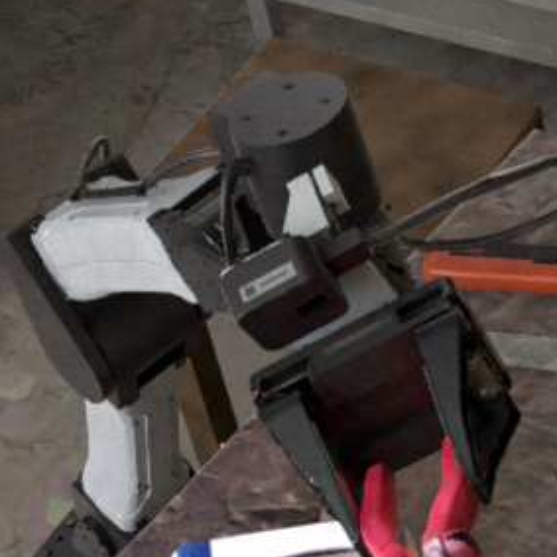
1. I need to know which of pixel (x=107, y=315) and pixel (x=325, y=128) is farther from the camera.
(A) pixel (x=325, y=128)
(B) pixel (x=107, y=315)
(B)
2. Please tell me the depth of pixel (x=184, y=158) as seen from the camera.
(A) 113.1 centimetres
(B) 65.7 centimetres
(A)
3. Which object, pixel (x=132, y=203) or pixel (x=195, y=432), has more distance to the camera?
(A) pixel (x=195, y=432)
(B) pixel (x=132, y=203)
(A)
